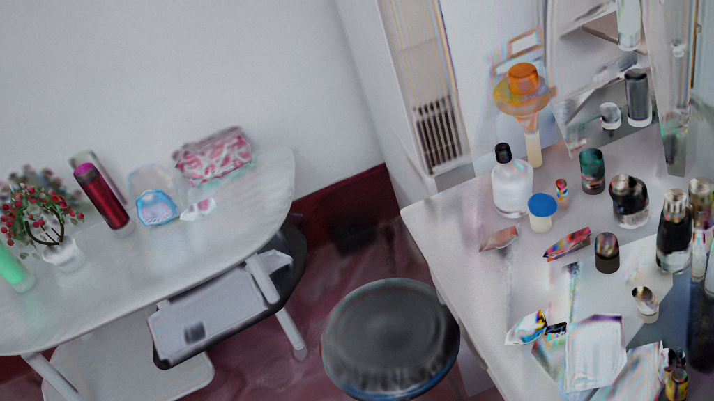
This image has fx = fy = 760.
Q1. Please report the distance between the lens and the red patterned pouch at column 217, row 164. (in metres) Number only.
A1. 2.14

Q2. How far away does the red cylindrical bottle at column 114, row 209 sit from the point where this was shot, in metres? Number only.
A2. 2.07

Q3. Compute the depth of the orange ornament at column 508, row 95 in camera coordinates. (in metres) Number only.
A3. 1.48

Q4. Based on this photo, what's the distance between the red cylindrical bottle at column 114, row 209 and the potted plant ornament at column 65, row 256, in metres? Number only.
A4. 0.18

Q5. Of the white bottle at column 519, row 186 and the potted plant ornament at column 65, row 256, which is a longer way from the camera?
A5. potted plant ornament

